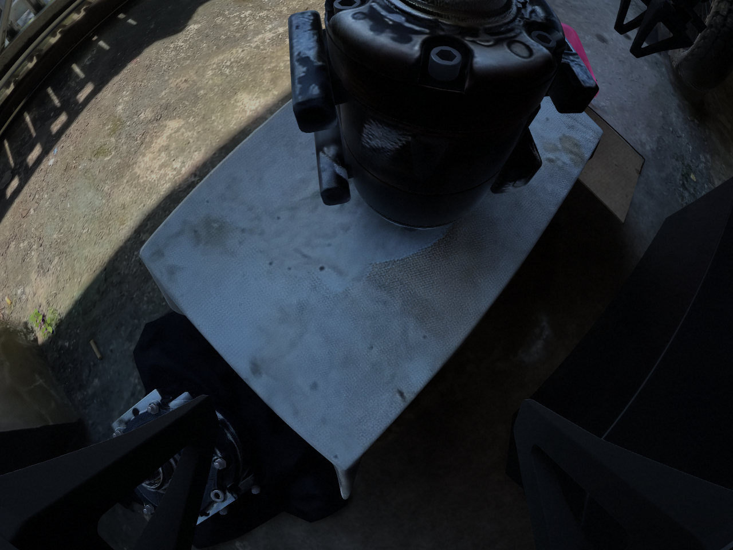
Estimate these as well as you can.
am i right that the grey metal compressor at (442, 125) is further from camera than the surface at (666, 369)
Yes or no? no
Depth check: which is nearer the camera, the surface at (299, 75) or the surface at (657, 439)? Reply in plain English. Weighing the surface at (299, 75) against the surface at (657, 439) for camera distance, the nearer is the surface at (299, 75).
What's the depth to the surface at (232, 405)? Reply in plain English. From the viewpoint of this photo, the surface at (232, 405) is 456 millimeters away.
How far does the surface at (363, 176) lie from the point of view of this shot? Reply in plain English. The image puts the surface at (363, 176) at a depth of 218 millimeters.
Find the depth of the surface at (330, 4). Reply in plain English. Relative to the camera, the surface at (330, 4) sits at a depth of 132 millimeters.
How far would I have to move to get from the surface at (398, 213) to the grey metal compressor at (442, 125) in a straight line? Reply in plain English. The distance from the surface at (398, 213) to the grey metal compressor at (442, 125) is 100 millimeters.
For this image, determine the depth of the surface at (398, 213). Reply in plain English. From the viewpoint of this photo, the surface at (398, 213) is 236 millimeters away.
